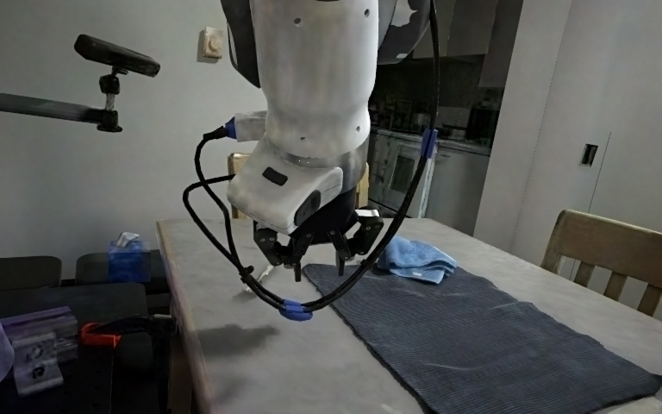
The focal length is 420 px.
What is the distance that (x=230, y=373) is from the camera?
43.5 centimetres

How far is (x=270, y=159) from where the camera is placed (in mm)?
338

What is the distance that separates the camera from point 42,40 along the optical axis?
4.578 ft

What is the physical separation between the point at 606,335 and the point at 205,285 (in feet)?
2.010

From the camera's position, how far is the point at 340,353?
49.8 cm

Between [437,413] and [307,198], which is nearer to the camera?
[307,198]

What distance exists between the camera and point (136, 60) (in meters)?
0.731

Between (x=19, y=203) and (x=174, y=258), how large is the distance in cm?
115.0

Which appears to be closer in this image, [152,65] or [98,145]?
[152,65]

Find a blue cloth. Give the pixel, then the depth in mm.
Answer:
[417,266], 757 mm

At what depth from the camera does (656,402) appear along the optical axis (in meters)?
0.482

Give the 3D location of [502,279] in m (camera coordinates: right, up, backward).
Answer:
(0.334, -0.142, -0.813)

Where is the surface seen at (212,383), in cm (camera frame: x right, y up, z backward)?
(-11.9, -17.7, -41.7)

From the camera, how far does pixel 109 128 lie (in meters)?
0.735

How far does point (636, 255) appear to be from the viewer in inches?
32.43

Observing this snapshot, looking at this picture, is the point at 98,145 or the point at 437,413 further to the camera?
the point at 98,145

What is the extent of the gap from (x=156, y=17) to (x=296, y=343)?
1461 mm

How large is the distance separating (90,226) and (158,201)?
0.262 meters
